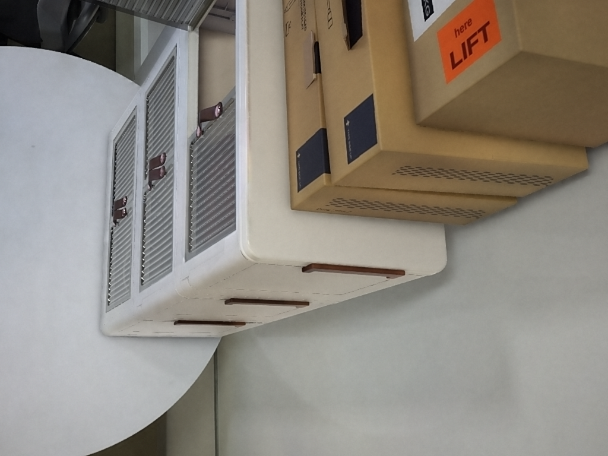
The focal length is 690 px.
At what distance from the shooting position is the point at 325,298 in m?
1.105

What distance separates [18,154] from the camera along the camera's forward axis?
1508 millimetres

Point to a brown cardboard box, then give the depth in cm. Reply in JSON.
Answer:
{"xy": [360, 80], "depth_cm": 70.0}

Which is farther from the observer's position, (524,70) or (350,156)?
(350,156)

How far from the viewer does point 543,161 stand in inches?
29.12

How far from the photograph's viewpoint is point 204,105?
44.59 inches

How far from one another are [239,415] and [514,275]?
36.42 inches

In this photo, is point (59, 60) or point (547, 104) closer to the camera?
point (547, 104)

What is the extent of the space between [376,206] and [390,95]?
0.639ft

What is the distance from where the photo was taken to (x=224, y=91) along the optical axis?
1.156m

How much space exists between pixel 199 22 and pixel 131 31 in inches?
49.55

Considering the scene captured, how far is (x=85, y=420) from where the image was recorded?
4.730ft

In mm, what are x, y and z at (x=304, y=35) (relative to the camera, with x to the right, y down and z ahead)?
(0, -231, 829)

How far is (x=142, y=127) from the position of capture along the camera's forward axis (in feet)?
4.388

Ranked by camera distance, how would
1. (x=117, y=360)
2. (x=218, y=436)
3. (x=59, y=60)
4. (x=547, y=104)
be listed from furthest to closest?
(x=218, y=436) → (x=59, y=60) → (x=117, y=360) → (x=547, y=104)

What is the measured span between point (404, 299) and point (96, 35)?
5.935 feet

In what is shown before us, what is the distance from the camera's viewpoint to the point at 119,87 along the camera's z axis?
165.6 centimetres

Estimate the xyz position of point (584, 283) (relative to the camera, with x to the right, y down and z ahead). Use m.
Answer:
(0.317, 0.063, 0.781)
